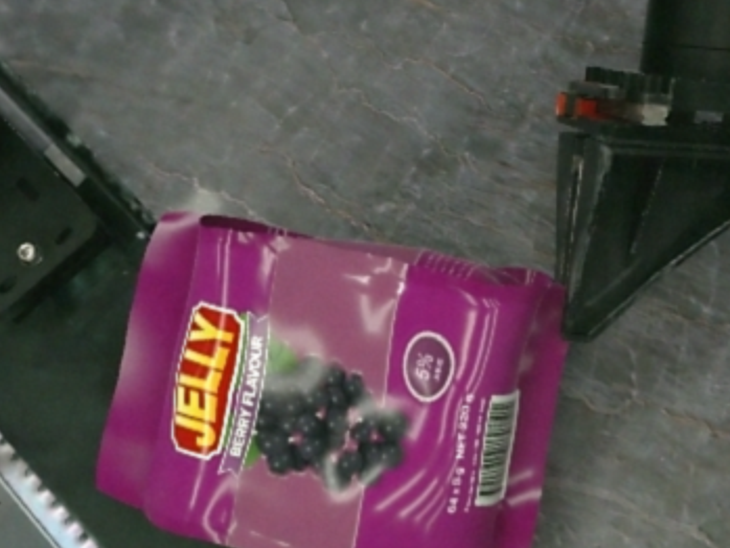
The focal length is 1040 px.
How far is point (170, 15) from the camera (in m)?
0.574
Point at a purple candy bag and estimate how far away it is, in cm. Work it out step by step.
Pixel: (327, 398)
Endpoints: (121, 364), (547, 447)
Apparent size = sqrt((547 - 121)**2 + (447 - 364)**2) = 434 px
Actual size ~ 18.6 cm
Distance from the camera = focal length * actual size / apparent size = 1040 * 18.6 / 434 = 44.6 cm
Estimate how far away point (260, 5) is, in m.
0.570
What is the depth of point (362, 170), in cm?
53.1
